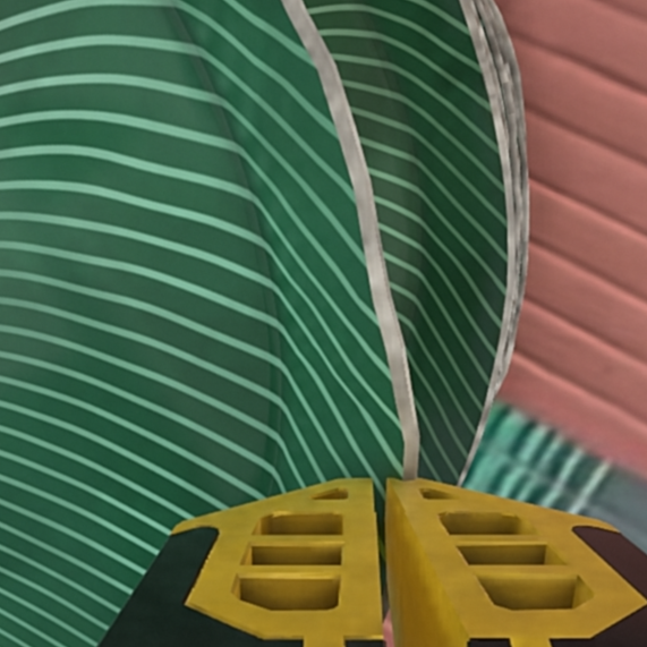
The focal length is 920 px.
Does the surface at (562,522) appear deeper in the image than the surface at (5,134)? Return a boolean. false
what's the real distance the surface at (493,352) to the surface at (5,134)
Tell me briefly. About 5.1 in apart.
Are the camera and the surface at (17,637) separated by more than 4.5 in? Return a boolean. true
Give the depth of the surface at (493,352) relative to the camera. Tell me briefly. I'd estimate 9.3 in.
